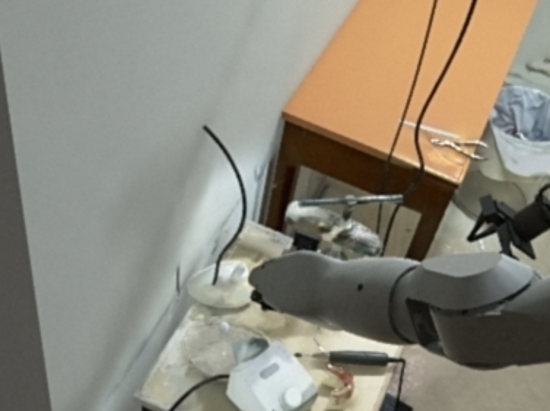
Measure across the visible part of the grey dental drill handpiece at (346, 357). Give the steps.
Real span ≈ 16.6 cm
Opposite edges: (309, 355), (401, 360)
Span in the image = √((401 - 309)² + (360 - 355)²) = 92 px
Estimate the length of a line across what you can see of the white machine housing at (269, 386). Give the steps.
Real span ≈ 14.7 cm
Opposite edges: (228, 384), (318, 390)
Span in the image = √((318 - 228)² + (390 - 384)²) = 90 px
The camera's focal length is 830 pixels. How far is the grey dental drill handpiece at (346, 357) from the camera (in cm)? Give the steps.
Distance from the camera = focal length × real span / span in the image = 830 × 16.6 / 92 = 149.8 cm
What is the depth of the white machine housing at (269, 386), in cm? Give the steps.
Distance from the camera = focal length × real span / span in the image = 830 × 14.7 / 90 = 135.6 cm
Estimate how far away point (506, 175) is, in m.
2.50
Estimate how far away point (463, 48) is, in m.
1.91
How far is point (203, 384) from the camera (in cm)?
136.3
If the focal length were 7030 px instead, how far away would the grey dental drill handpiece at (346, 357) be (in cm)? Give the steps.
Distance from the camera = focal length × real span / span in the image = 7030 × 16.6 / 92 = 1268.5 cm
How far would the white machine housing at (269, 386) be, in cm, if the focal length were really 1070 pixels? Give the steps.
Distance from the camera = focal length × real span / span in the image = 1070 × 14.7 / 90 = 174.8 cm
